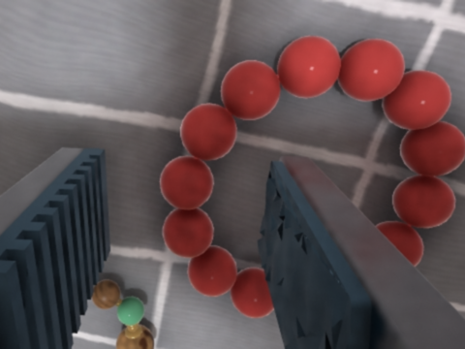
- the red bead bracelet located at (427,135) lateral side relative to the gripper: right
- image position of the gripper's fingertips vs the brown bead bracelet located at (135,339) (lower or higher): higher
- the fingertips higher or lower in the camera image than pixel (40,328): higher
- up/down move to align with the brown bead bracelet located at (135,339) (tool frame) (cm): down by 5.0
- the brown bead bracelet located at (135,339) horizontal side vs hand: left
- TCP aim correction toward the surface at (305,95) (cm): right by 2.7; up by 2.1
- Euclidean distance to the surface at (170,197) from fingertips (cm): 1.0
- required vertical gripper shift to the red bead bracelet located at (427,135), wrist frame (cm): up by 1.2
